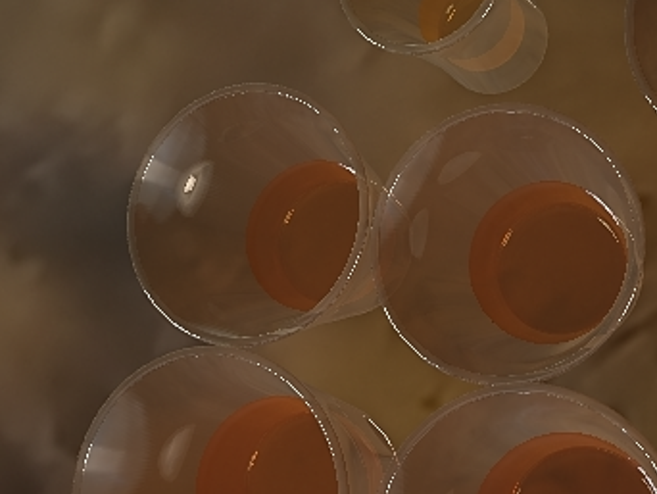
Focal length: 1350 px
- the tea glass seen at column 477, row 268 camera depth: 37.1 cm
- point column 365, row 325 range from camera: 40.9 cm
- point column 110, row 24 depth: 45.7 cm
